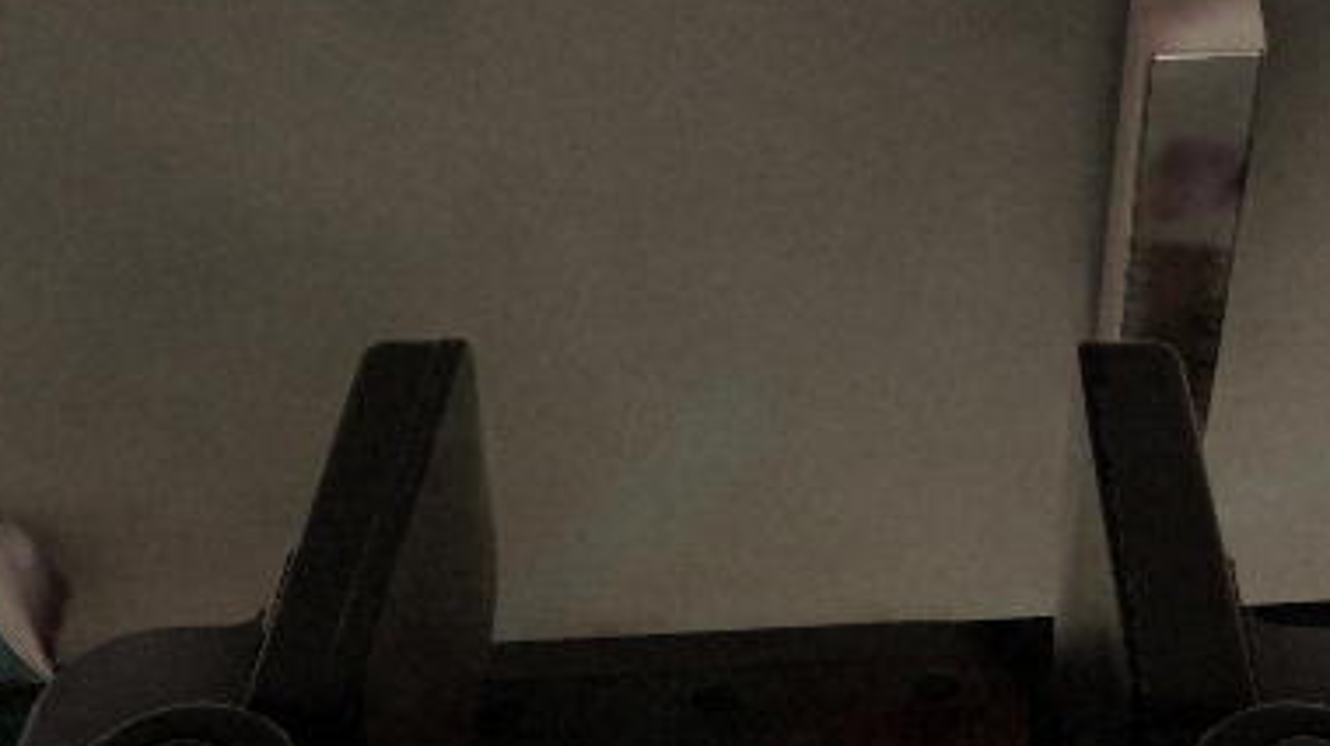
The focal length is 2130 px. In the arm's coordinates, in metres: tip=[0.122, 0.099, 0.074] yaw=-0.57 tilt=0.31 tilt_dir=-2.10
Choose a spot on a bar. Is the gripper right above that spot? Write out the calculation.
Bar: pixel (1202, 43)
Going straight down, the gripper lands at: (776, 62)
Offset right in the picture ~ 0.032 m
Offset up in the picture ~ 0.012 m
Picture right, in the arm's axes = (cos(yaw), sin(yaw)) = (cos(-0.57), sin(-0.57)) = (0.842, -0.540)
Picture up, in the arm's axes = (-sin(yaw), cos(yaw)) = (0.540, 0.842)
Move = offset right * picture right + offset up * picture up = 0.032 * (0.842, -0.540) + 0.012 * (0.540, 0.842) = (0.033, -0.007) m
Goal = tip + move = (0.122, 0.099) + (0.033, -0.007) = (0.155, 0.092) m
Distance to move = sqrt(0.033**2 + (-0.007)**2) = 0.034 m
Lined up (within 0.02 m)? 0.034 >= 0.02, so no
